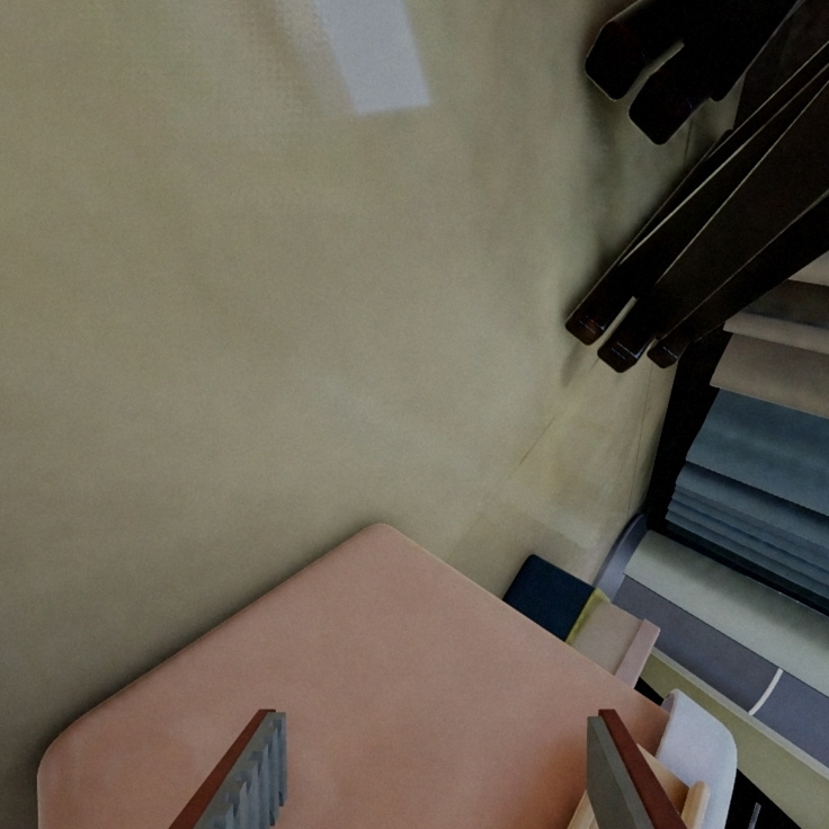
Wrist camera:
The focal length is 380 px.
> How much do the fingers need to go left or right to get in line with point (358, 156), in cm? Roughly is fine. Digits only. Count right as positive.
-3
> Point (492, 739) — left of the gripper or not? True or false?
False.
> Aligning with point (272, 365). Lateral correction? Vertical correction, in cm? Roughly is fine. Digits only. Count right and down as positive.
(-7, -10)
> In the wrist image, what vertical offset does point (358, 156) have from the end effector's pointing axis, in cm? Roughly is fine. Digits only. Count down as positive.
-17
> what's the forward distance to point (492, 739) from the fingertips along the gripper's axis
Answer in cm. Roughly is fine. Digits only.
4
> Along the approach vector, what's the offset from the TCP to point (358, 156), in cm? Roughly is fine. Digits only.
6
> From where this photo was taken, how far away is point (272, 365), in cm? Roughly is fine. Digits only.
14
